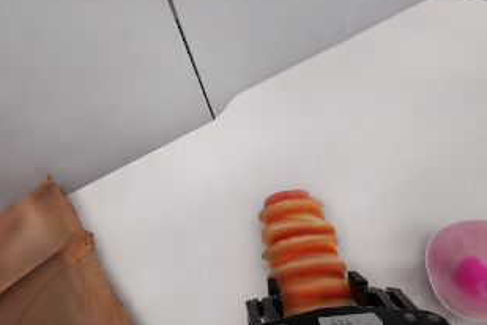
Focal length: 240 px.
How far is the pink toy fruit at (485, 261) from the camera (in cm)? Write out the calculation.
Physical size ≈ 6.6 cm
Endpoints: (485, 219), (485, 321)
Apparent size = 321 - 219 = 102 px
Depth = focal length × physical size / apparent size = 240 × 6.6 / 102 = 15.5 cm
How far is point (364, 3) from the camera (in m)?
0.344
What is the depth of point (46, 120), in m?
0.260
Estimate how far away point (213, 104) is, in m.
0.349
